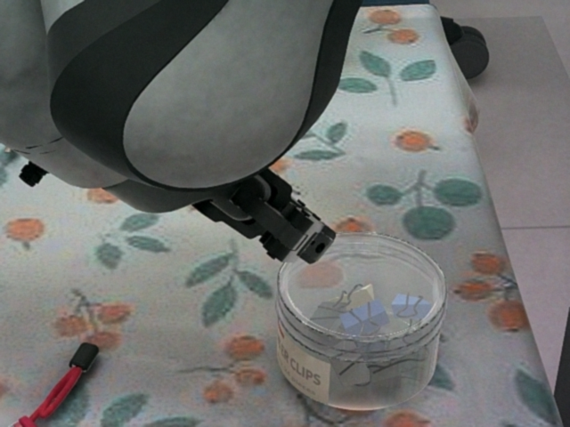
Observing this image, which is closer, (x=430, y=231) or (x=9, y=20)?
(x=9, y=20)

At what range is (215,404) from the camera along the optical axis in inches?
33.28

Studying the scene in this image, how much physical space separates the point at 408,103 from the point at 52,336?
1.091 feet

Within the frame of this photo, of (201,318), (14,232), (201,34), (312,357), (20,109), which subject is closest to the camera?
(201,34)

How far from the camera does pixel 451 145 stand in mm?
1045

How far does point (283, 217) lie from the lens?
2.371ft

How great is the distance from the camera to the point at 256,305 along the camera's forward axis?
0.911 meters

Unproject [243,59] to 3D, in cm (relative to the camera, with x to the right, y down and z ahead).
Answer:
(-1.3, -5.0, 49.3)

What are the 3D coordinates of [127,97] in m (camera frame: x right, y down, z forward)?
(-0.051, -0.038, 0.497)

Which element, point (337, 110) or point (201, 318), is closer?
point (201, 318)

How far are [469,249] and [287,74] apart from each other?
47.2 centimetres

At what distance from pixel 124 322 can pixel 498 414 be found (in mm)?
223

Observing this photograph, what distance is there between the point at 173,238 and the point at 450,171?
195 mm

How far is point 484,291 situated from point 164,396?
0.685ft

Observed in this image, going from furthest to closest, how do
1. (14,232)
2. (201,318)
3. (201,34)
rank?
1. (14,232)
2. (201,318)
3. (201,34)

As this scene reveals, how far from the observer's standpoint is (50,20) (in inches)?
20.77

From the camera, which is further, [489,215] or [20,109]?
[489,215]

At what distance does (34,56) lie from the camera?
23.34 inches

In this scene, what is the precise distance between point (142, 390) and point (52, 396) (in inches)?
1.96

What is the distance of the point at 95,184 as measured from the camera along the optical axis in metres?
0.670

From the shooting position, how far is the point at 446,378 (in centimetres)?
86.5

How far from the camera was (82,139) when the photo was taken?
20.59 inches

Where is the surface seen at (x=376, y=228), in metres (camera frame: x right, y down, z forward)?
(0.058, 0.009, 0.972)
